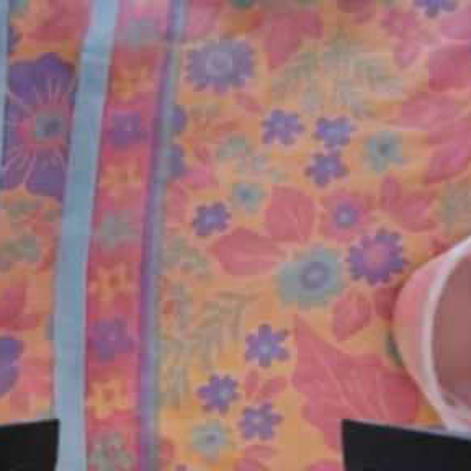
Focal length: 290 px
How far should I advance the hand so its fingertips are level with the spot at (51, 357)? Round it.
About 12 cm
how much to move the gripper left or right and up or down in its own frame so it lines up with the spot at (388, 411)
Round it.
Right: 13 cm / down: 4 cm
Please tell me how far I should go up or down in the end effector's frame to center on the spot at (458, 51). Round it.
Up: 23 cm
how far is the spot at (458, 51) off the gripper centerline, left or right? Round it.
Right: 20 cm
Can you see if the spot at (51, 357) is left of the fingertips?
Yep
